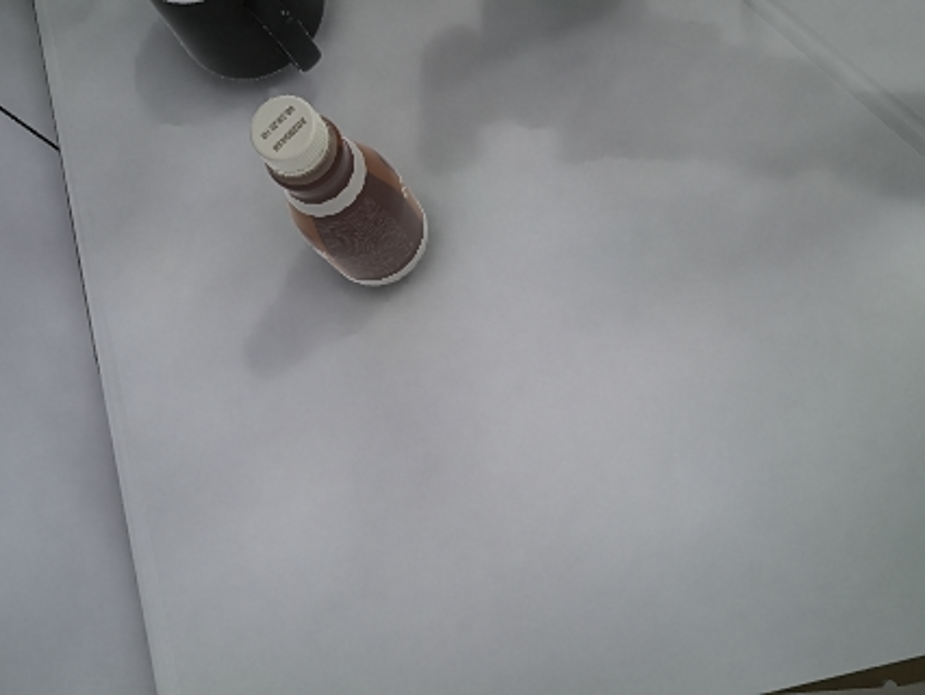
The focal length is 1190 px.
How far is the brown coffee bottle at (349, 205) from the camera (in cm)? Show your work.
True size: about 5.7 cm
Edge pixels: (310, 245), (390, 165)
Size in pixels = sqrt((390 - 310)^2 + (245 - 165)^2) = 113 px
Distance from the camera = focal length * true size / size in pixels = 1190 * 5.7 / 113 = 60.0 cm
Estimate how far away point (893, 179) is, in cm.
61.5
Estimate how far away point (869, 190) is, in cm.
61.7
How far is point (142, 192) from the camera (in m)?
0.722
